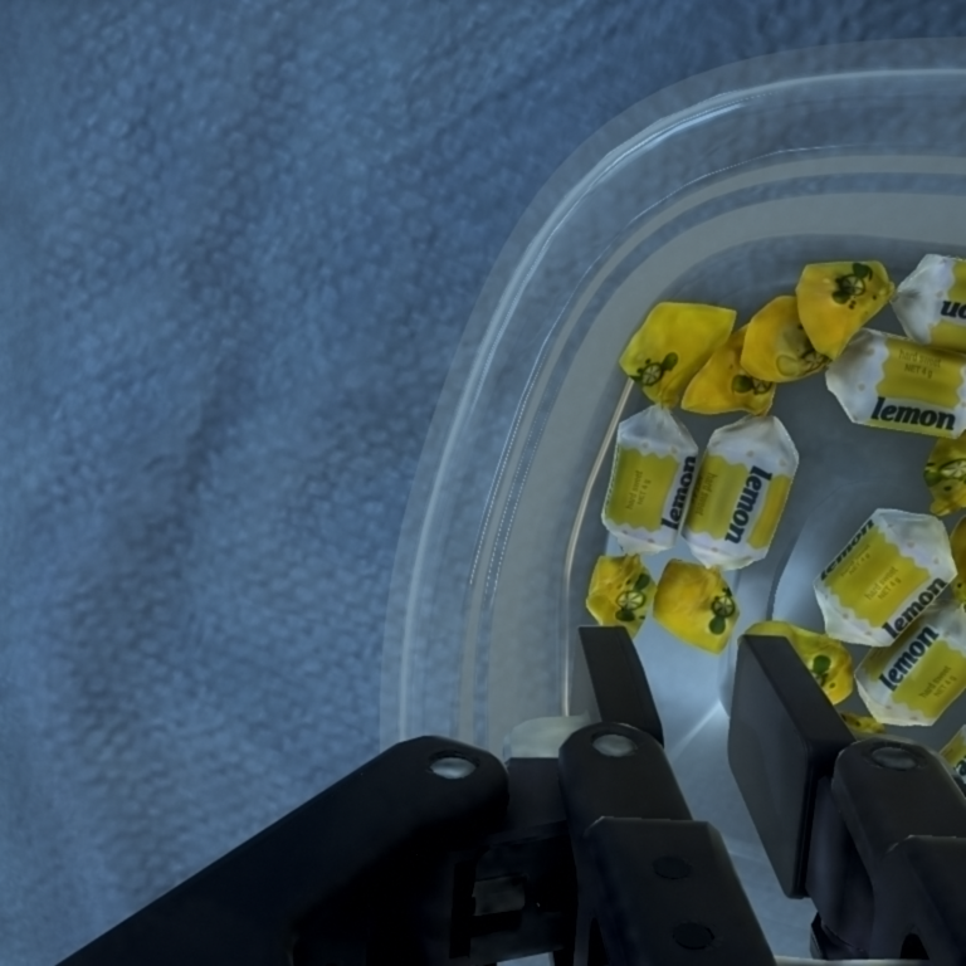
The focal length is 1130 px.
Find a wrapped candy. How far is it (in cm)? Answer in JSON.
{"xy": [658, 352], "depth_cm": 19.4}
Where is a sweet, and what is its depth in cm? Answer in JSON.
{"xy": [756, 460], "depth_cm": 18.9}
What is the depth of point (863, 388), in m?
0.184
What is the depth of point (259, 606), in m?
0.227
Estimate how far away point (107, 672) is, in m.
0.230
